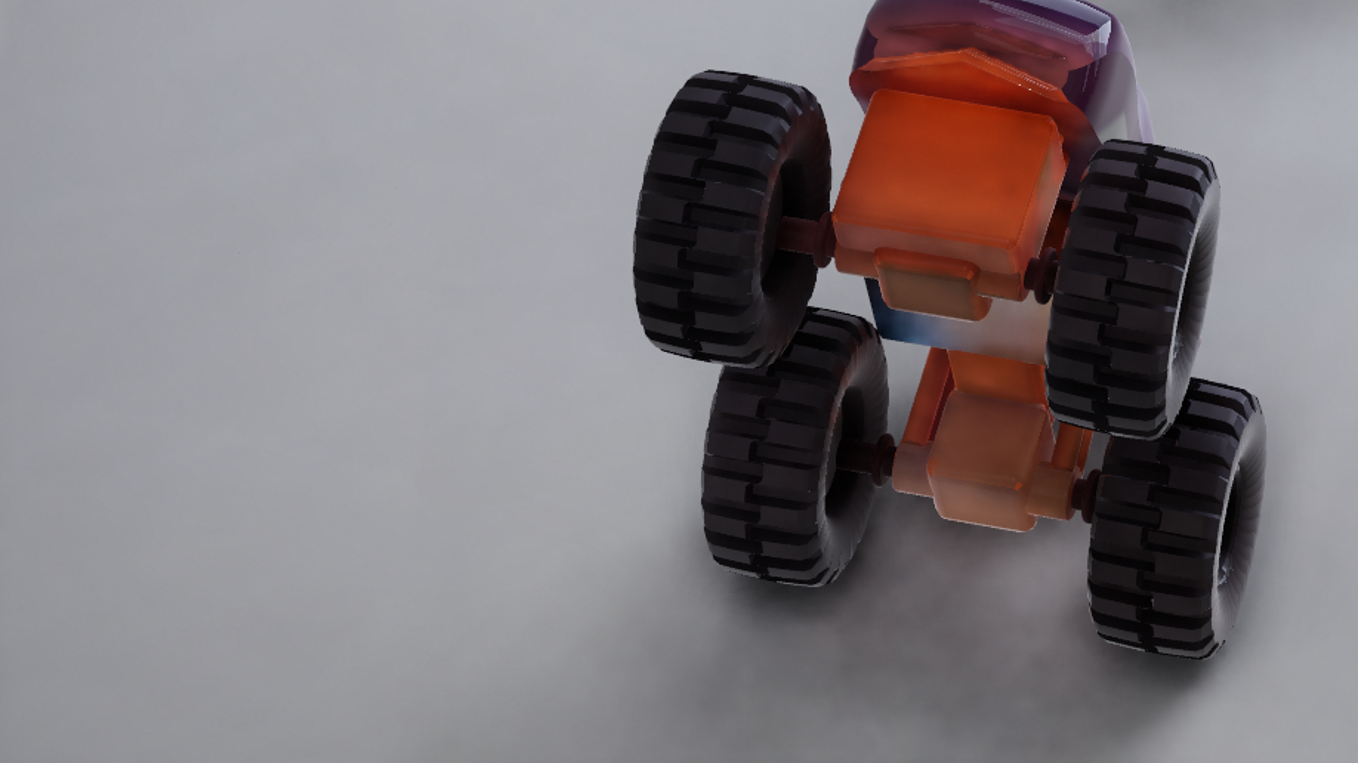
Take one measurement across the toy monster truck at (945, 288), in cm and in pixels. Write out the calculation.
Actual size ≈ 5.5 cm
Edges: (634, 230), (1201, 337)
Size in the image = √((1201 - 634)² + (337 - 230)²) = 577 px
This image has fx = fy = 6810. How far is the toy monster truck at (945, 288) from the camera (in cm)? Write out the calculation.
Depth = focal length · actual size / size in the image = 6810 · 5.5 / 577 = 64.9 cm
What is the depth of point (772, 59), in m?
0.755
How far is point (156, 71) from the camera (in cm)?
76.0
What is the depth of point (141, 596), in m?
0.694
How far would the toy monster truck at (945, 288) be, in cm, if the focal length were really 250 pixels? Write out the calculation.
Depth = focal length · actual size / size in the image = 250 · 5.5 / 577 = 2.4 cm
